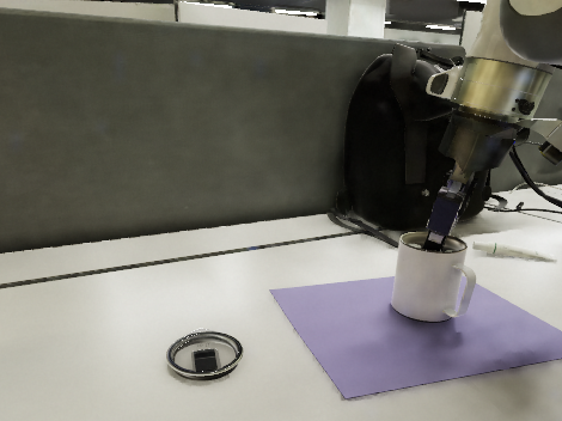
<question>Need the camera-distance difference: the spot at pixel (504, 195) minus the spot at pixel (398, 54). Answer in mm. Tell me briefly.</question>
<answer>Just about 420 millimeters.</answer>
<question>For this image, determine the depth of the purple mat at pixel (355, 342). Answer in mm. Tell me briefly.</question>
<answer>Approximately 505 millimeters.</answer>
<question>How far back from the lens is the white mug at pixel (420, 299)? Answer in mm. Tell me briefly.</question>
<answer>552 millimeters, roughly.</answer>
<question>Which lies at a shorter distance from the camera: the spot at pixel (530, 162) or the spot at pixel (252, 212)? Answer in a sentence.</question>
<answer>It's the spot at pixel (252, 212).</answer>
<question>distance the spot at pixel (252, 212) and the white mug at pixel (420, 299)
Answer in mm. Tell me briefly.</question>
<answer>approx 534 millimeters</answer>
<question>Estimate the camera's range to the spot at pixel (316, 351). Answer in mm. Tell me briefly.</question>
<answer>Around 483 millimeters.</answer>
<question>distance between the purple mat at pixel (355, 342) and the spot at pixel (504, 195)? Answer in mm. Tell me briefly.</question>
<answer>About 1065 millimeters apart.</answer>
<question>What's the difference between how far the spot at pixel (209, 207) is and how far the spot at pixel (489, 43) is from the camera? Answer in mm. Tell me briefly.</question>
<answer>497 millimeters more distance.</answer>
